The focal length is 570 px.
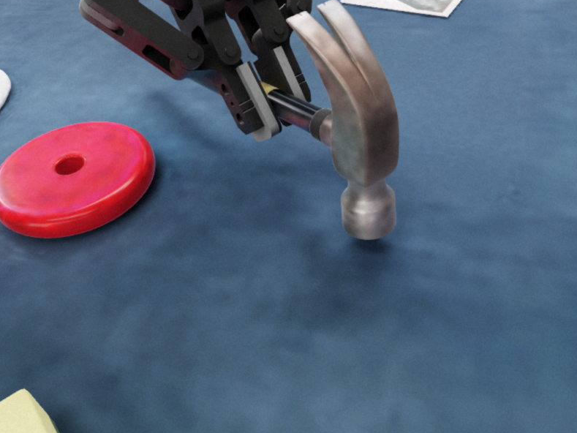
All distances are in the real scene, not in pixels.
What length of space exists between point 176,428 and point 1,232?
166 mm

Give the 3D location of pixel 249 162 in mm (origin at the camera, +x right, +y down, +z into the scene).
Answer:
(-23, -32, 334)

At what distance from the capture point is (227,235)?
0.29 meters

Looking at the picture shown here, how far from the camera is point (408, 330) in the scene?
24.1 centimetres

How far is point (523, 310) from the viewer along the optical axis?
244mm

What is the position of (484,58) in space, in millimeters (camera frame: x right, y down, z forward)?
(133, -107, 394)

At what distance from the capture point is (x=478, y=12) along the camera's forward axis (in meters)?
0.44

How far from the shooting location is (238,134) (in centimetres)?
35.6

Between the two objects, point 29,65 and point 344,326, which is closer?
point 344,326

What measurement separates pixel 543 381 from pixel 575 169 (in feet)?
0.44

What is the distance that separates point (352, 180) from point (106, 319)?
12.9cm

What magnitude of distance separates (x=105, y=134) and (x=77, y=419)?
0.591ft

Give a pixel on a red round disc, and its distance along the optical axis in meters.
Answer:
[25, 190], 0.308 meters

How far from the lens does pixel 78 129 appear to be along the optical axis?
0.35m

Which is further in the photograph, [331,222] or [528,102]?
[528,102]

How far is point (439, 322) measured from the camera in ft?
0.80

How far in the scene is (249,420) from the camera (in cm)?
21.7

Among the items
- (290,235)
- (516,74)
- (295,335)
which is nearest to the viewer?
(295,335)
